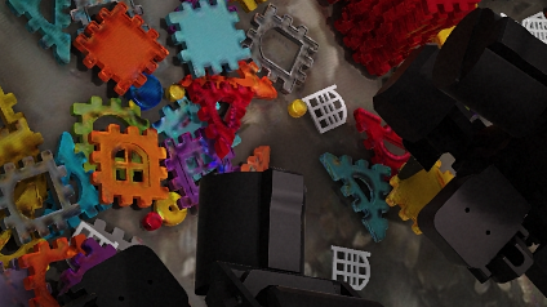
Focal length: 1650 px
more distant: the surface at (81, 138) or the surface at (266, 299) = The surface at (81, 138)
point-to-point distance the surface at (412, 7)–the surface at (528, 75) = 205 millimeters
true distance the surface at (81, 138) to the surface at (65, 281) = 104 millimeters
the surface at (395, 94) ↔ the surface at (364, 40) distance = 150 millimeters
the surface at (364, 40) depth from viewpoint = 1203 millimeters
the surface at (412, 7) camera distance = 1155 millimeters
